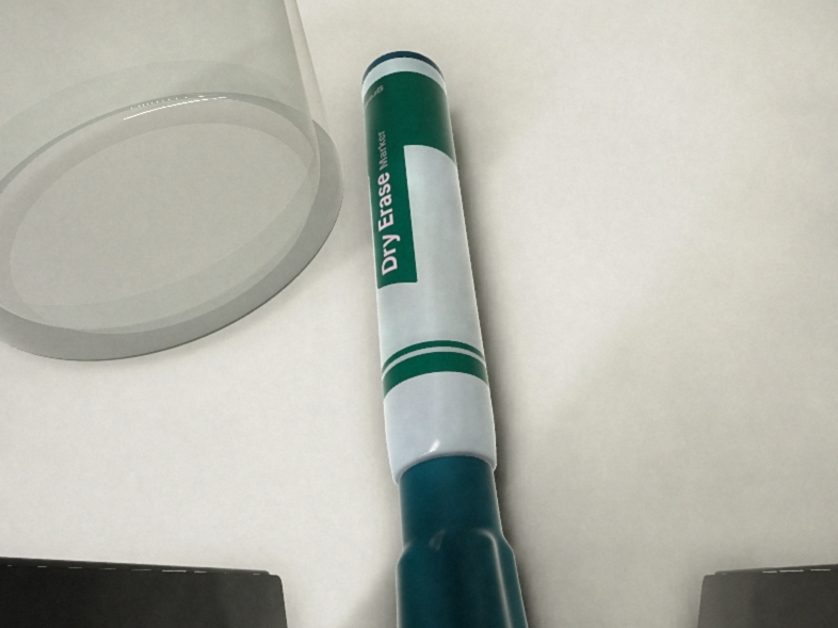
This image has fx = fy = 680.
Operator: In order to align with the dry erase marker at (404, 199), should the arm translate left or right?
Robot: left
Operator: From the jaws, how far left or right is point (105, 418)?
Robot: left by 6.8 centimeters
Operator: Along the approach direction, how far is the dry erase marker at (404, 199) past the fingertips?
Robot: 5.9 centimeters
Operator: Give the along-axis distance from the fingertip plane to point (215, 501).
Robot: 2.8 centimeters
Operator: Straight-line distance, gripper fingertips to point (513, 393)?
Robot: 4.4 centimeters
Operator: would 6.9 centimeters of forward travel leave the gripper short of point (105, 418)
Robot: nope
